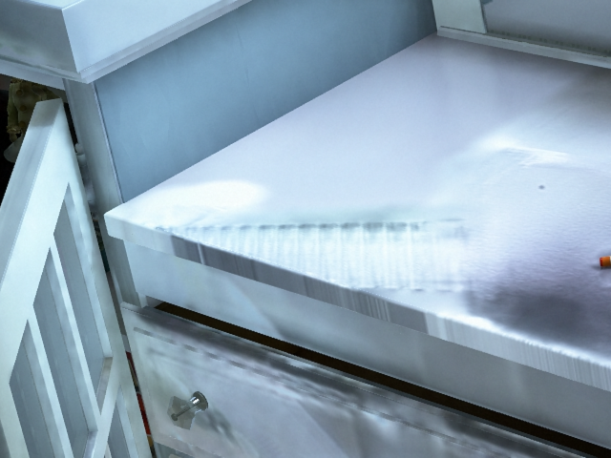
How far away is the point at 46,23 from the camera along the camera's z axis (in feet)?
7.186

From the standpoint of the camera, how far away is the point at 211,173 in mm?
2312

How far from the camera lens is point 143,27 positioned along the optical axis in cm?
223.1

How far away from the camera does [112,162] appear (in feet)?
7.446

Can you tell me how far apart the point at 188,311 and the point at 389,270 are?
0.344 m

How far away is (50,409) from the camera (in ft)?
6.678

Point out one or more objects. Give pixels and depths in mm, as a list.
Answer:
- cupboard door [63,373]: 2136 mm

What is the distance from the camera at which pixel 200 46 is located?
231.3cm

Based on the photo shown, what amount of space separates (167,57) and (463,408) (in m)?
0.426

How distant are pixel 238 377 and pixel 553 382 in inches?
14.78

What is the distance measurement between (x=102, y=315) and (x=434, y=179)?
343 mm

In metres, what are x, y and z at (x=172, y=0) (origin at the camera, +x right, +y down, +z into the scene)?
(-0.121, -0.208, 2.248)

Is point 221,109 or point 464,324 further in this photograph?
point 221,109

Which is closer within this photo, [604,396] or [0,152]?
[604,396]

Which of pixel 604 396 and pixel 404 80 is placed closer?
pixel 604 396

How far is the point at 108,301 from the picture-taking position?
2.337m

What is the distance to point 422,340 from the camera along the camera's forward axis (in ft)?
6.684

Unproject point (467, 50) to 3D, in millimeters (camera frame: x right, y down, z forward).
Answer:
(162, -179, 2467)
